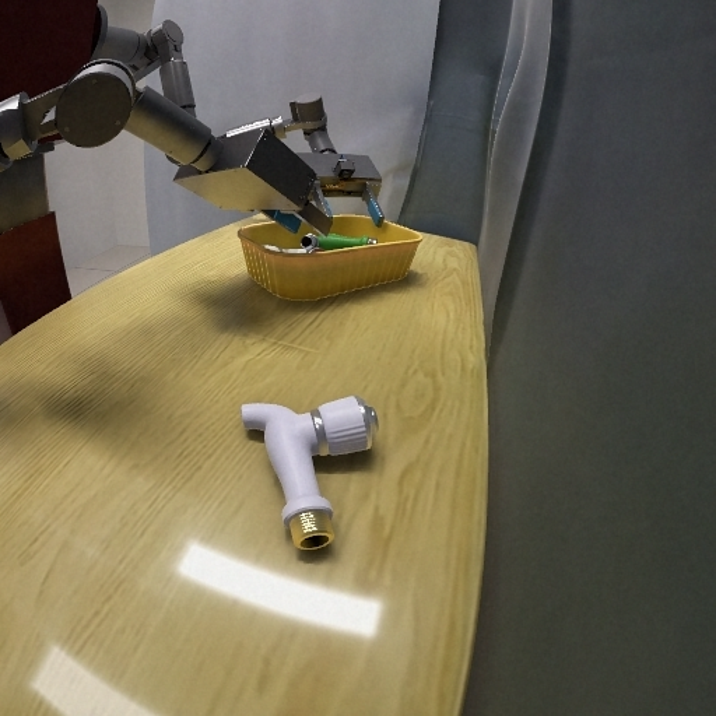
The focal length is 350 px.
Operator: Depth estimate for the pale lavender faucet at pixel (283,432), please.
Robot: The distance between the camera and the pale lavender faucet at pixel (283,432) comes out to 19.8 centimeters.
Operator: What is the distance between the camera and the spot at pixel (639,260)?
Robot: From the lens, the spot at pixel (639,260) is about 9.9 centimeters away.
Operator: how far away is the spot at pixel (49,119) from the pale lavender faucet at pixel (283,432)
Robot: As the crow flies, the pale lavender faucet at pixel (283,432) to the spot at pixel (49,119) is 25.5 centimeters.
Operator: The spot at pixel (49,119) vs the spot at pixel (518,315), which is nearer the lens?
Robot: Of the spot at pixel (49,119) and the spot at pixel (518,315), the lower depth value goes to the spot at pixel (49,119).
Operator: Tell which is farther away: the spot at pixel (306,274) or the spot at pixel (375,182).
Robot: Between the spot at pixel (306,274) and the spot at pixel (375,182), the one lying at greater depth is the spot at pixel (375,182).
